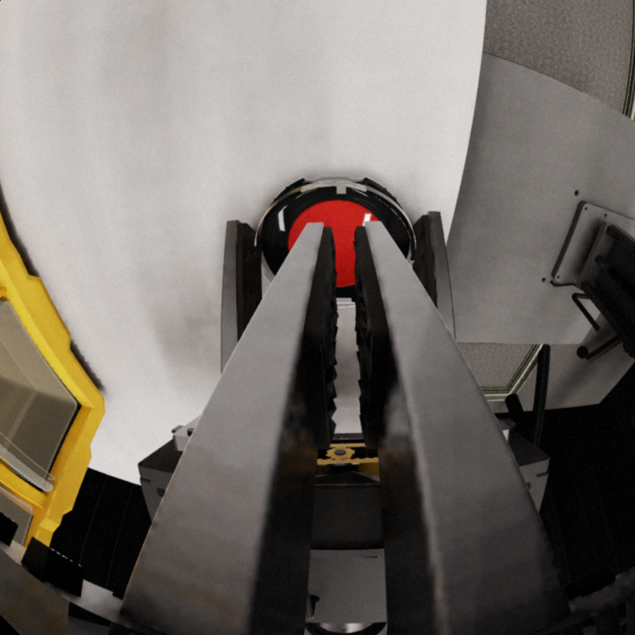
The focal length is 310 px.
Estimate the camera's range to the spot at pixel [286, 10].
Maybe 6.8 centimetres.

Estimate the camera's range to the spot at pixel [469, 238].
Maybe 45.9 centimetres.

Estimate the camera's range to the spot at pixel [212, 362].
Maybe 18.4 centimetres.

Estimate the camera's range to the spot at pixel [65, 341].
Maybe 17.3 centimetres.

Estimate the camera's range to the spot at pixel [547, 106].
Maybe 29.4 centimetres.

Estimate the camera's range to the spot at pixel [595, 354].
Maybe 94.4 centimetres.

